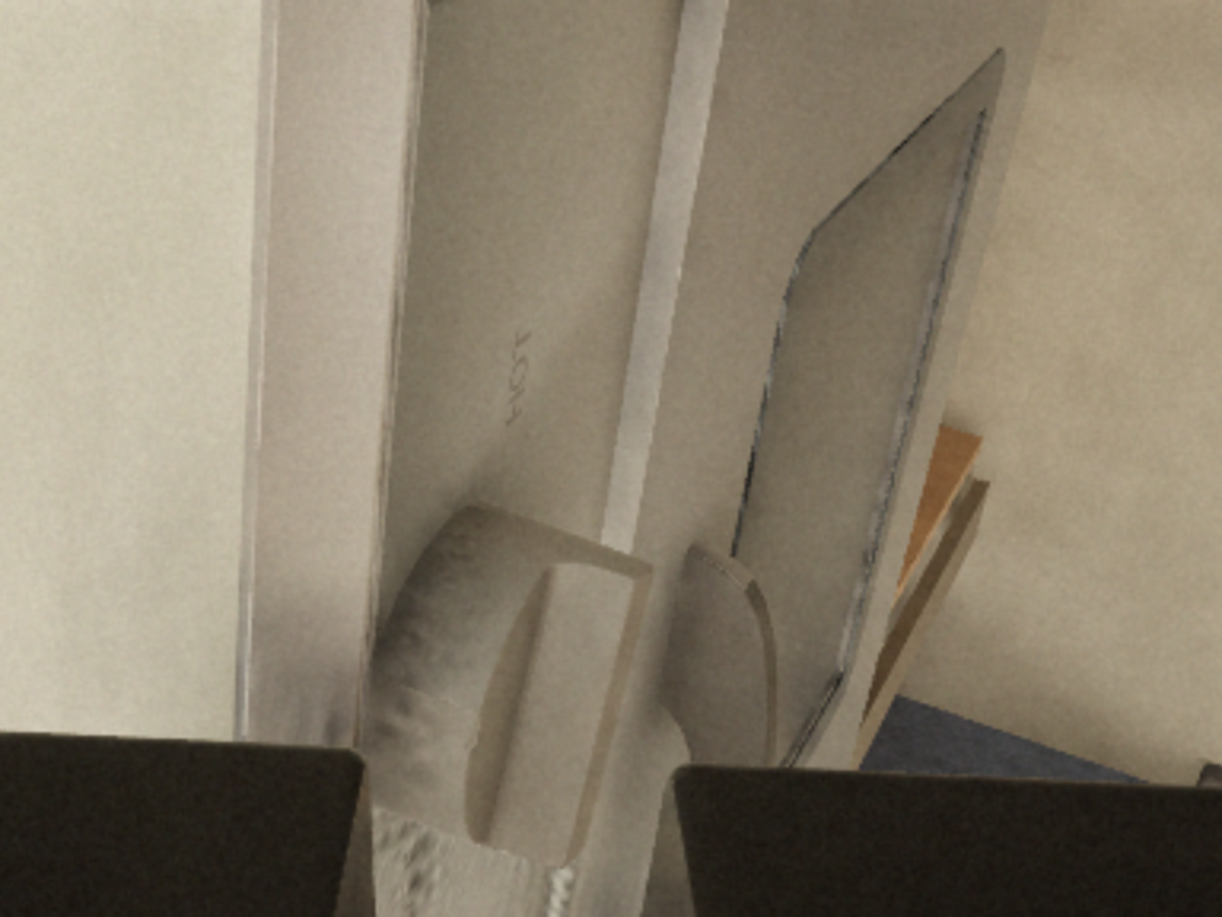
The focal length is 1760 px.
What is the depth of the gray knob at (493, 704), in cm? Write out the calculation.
True size ≈ 3.8 cm
Edge pixels: (453, 836), (548, 526)
Apparent size = √((548 - 453)² + (836 - 526)²) = 324 px
Distance from the camera = focal length · true size / apparent size = 1760 · 3.8 / 324 = 20.6 cm
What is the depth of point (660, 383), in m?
0.25
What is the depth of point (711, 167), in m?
0.24
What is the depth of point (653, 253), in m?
0.24
